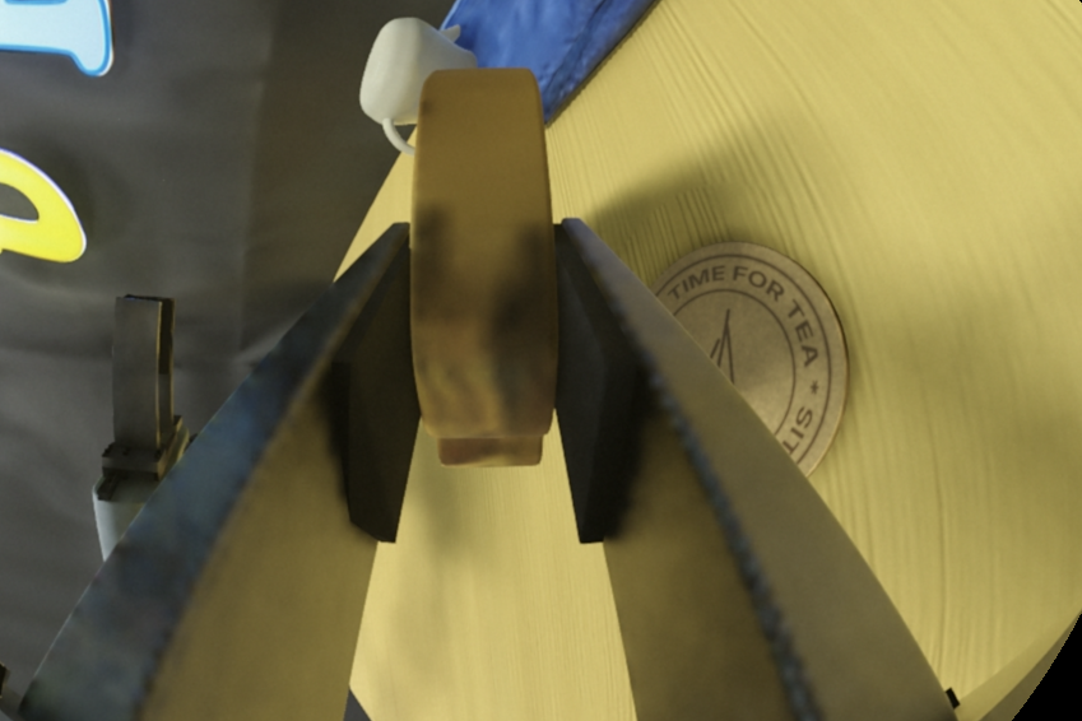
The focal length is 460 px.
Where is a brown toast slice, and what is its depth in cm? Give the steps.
Location: (465, 405)
Endpoints: (410, 267), (555, 267)
Size in the image = 555 - 410 = 145 px
Actual size ≈ 2.3 cm
Depth = focal length · actual size / size in the image = 460 · 2.3 / 145 = 7.3 cm
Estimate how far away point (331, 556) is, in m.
0.037
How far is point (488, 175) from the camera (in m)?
0.075
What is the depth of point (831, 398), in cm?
10.8
